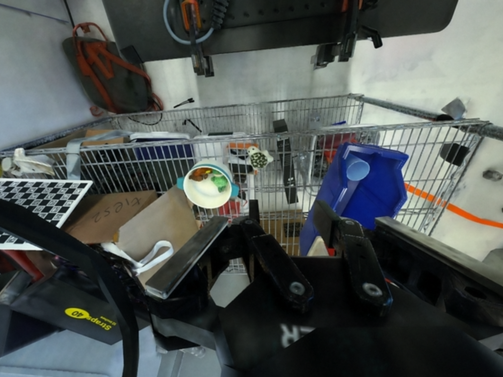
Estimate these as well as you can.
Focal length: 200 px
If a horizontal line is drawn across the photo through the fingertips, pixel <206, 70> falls above it.
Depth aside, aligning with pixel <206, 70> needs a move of 132 mm to the left and 178 mm up.
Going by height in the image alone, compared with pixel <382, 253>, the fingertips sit higher.
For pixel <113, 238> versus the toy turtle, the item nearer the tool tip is the toy turtle.
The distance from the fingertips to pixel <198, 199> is 410 mm.
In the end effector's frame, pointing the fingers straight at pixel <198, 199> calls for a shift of 174 mm to the left and 137 mm down.
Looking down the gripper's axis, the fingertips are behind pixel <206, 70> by 335 mm.
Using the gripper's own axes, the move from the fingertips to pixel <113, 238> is 313 mm to the left, 159 mm down and 182 mm forward.
